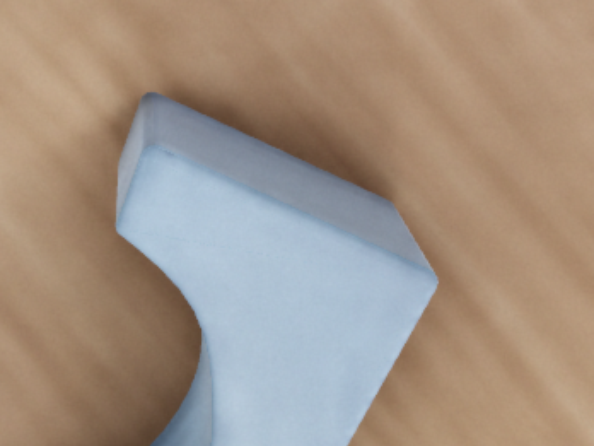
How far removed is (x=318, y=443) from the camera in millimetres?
159

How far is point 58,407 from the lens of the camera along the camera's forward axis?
18.6 cm

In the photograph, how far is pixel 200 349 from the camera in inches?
7.33

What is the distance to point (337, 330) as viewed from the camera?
0.514 feet

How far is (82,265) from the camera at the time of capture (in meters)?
0.183

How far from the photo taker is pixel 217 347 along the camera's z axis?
0.156 m

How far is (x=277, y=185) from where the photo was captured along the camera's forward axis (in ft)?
0.529

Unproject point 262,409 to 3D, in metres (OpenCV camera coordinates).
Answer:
(-0.003, 0.018, 0.158)

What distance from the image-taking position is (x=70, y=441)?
187 mm

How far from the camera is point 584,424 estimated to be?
0.629 feet
